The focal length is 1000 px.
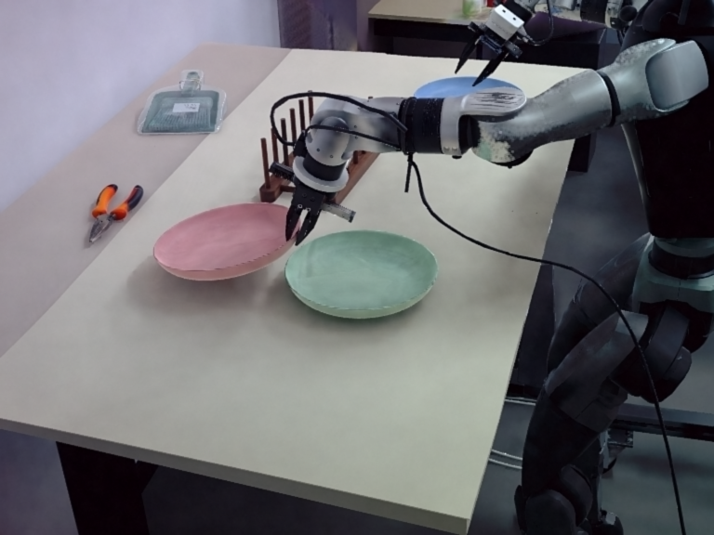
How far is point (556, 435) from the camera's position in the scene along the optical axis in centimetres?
143.2

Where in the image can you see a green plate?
(403, 269)

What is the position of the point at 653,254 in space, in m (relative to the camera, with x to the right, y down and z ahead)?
(0.406, -0.017, 1.373)

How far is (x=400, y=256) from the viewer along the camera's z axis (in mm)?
1303

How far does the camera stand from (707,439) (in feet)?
6.587

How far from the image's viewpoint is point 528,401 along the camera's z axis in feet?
7.478

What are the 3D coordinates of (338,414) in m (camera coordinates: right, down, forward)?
(-0.019, 0.154, 1.049)

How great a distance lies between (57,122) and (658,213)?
0.949 meters

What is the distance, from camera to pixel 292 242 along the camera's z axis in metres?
1.238

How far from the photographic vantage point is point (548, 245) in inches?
113.23

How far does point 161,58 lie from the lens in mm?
1960

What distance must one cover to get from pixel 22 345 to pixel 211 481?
986 millimetres

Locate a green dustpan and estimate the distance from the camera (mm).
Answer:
[189, 99], 1746 mm

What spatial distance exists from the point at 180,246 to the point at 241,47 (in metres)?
0.864

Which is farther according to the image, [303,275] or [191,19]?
[191,19]

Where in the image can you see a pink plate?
(236, 238)

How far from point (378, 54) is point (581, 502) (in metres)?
0.971

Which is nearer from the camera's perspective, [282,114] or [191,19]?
[282,114]

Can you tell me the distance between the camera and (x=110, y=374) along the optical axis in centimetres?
112.1

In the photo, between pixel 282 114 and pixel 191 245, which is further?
pixel 282 114
